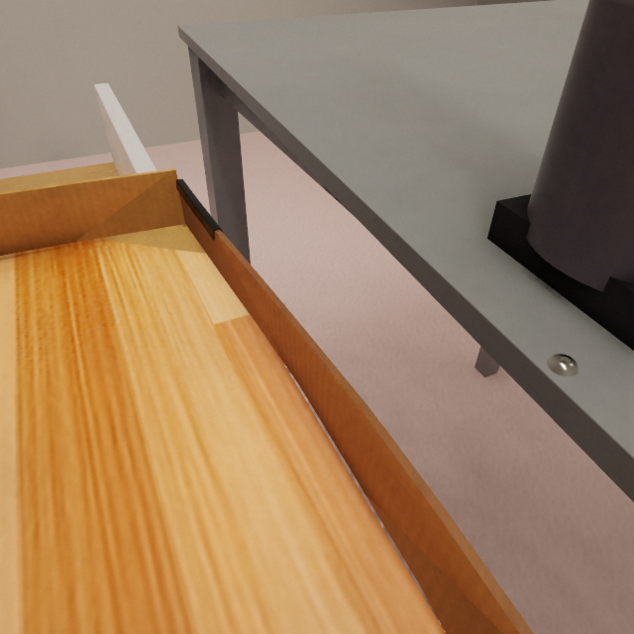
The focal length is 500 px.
1. Estimate the distance from the camera to the surface at <616, 448>. Measure in centimeters. Roughly is fine. Number only.
13
2. Which is closer to where the photo was taken from, the surface at <507, 53> or the surface at <566, 259>?
surface at <566, 259>
3. What depth would a depth sensor at the camera report for the surface at <271, 341>? Measure in centimeters. Roughly is fine. Number only.
17
4. Can you estimate how far the surface at <259, 316> is from the surface at <616, 448>? Measure in centimeters. Roughly is fine. Number only.
11
5. What's the range from the camera to the surface at <616, 434>? Measure in centimeters. Roughly is fine. Number only.
13
6. What distance is there between the surface at <507, 53> and the surface at <271, 341>? Measure in centimeters. Roughly is fine. Number only.
45
7. How far into the scene is the surface at <284, 316>, counting from the camera? Measure in centimeters. Roughly is fine. Number only.
15
